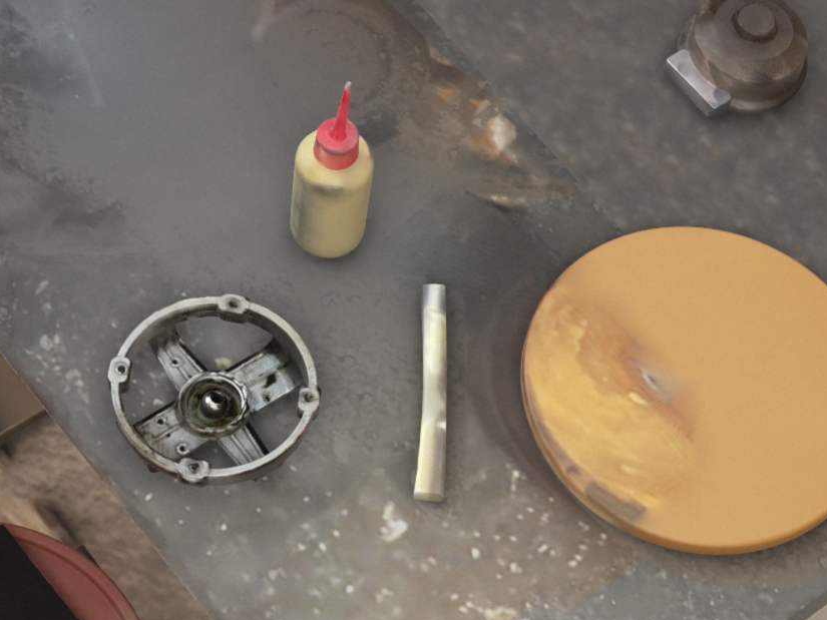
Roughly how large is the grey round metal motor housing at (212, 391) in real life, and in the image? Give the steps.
Real span ≈ 10.7 cm
Edge pixels: (114, 412), (315, 371)
Span in pixels = √((315 - 114)² + (412 - 371)²) = 205 px
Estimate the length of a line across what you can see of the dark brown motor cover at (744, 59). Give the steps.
Real span ≈ 8.3 cm
Edge pixels: (666, 59), (806, 59)
Span in pixels = 806 - 666 = 140 px
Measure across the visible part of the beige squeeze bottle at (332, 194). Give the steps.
Real span ≈ 4.1 cm
Edge pixels: (292, 190), (368, 199)
Span in pixels = √((368 - 292)² + (199 - 190)²) = 77 px
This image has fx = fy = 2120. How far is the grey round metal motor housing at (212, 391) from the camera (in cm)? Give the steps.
Distance from the camera = focal length · real span / span in pixels = 2120 · 10.7 / 205 = 110.7 cm
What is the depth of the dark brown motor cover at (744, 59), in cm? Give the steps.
Distance from the camera = focal length · real span / span in pixels = 2120 · 8.3 / 140 = 125.7 cm
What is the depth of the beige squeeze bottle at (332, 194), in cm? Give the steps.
Distance from the camera = focal length · real span / span in pixels = 2120 · 4.1 / 77 = 112.9 cm
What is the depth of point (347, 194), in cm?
113.3
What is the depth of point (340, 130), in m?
1.110
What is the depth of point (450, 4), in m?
1.290
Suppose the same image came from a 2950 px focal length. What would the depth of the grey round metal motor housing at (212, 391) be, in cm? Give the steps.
Distance from the camera = focal length · real span / span in pixels = 2950 · 10.7 / 205 = 154.0 cm
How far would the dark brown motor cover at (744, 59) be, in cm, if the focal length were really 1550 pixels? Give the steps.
Distance from the camera = focal length · real span / span in pixels = 1550 · 8.3 / 140 = 91.9 cm
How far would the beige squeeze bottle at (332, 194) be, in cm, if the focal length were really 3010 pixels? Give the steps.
Distance from the camera = focal length · real span / span in pixels = 3010 · 4.1 / 77 = 160.3 cm
